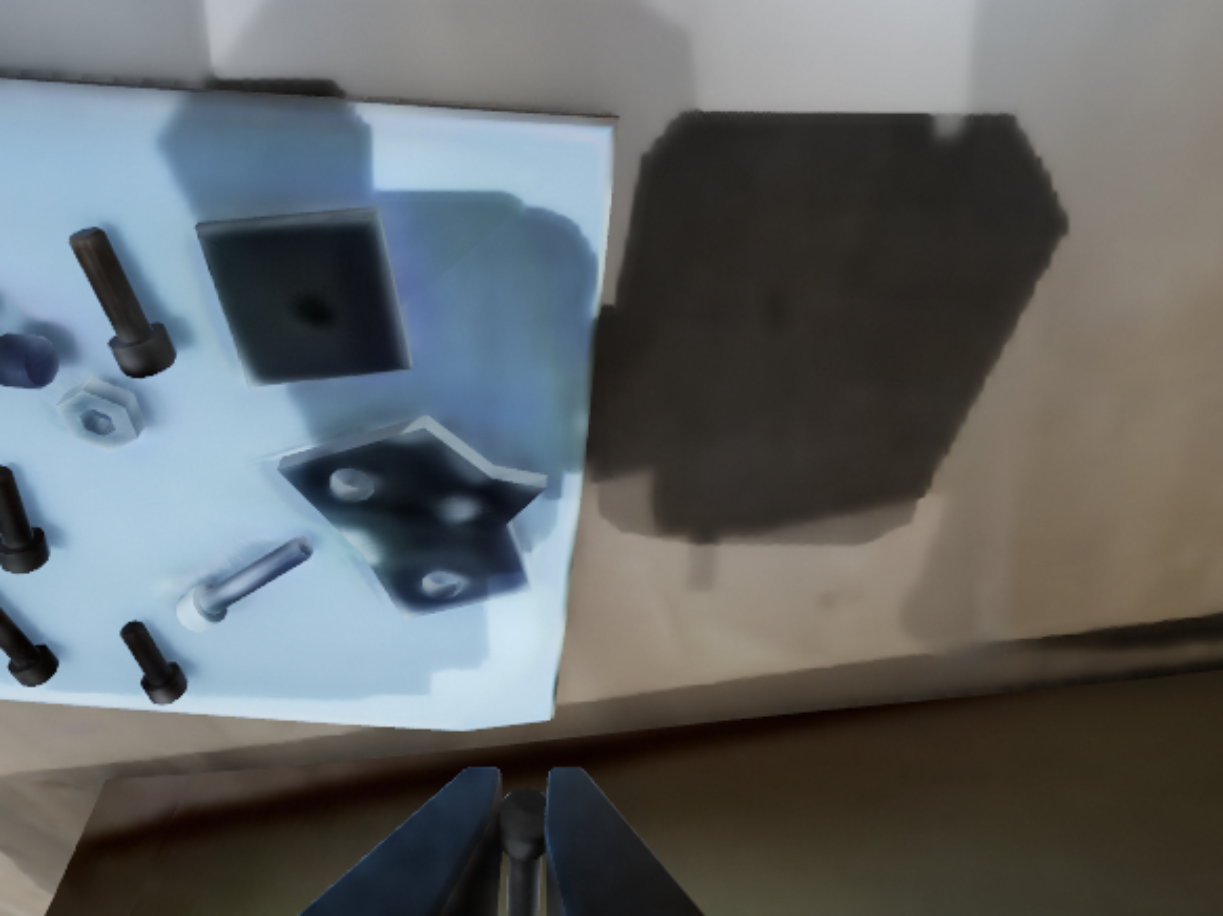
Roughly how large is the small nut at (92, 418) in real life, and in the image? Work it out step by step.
True size ≈ 1.0 cm
Opposite edges: (67, 432), (136, 397)
Apparent size = √((136 − 67)² + (432 − 397)²) = 77 px
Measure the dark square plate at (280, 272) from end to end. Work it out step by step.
True size ≈ 2.1 cm
Opposite edges: (221, 305), (396, 285)
Apparent size = √((396 − 221)² + (305 − 285)²) = 176 px
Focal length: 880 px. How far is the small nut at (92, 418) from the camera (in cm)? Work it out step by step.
Distance from the camera = focal length × true size / apparent size = 880 × 1.0 / 77 = 11.4 cm
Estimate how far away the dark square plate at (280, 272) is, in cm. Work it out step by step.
Distance from the camera = focal length × true size / apparent size = 880 × 2.1 / 176 = 10.5 cm
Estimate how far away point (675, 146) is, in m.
0.096
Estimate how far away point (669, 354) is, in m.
0.114
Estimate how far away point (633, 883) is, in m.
0.073
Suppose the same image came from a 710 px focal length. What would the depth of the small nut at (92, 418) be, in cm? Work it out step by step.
Distance from the camera = focal length × true size / apparent size = 710 × 1.0 / 77 = 9.2 cm
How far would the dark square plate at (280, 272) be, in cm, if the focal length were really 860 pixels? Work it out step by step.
Distance from the camera = focal length × true size / apparent size = 860 × 2.1 / 176 = 10.3 cm
